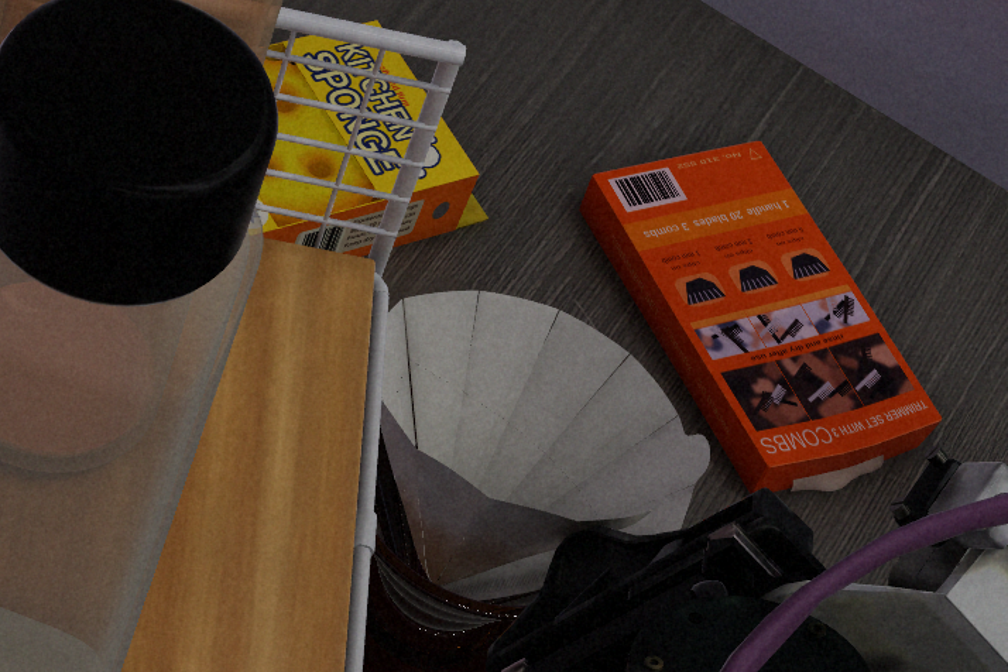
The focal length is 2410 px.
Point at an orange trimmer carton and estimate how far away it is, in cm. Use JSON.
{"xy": [747, 315], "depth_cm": 112.8}
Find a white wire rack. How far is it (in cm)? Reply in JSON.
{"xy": [445, 51], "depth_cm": 52.6}
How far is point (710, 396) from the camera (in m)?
1.11
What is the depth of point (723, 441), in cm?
110.7
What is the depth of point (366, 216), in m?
1.10
